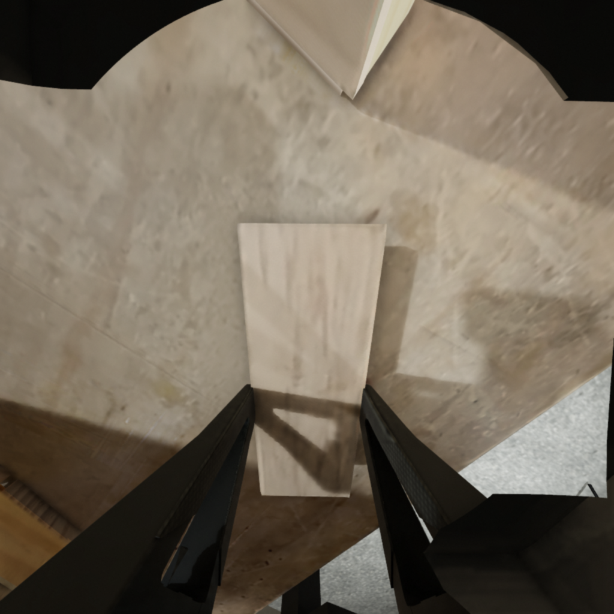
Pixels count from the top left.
Estimate, in the real 3D scene, the distance from the wood block @ (285, 295) to pixel (335, 251). Tell me briefly.
Roughly 1.1 inches.

Along the viewing direction, how far away is the wood block @ (285, 295)? Answer in a sentence.
Its depth is about 3.0 inches.

Need the closer of pixel (120, 408) and pixel (476, 265) to the camera. Answer in a sentence.
That's pixel (476, 265).

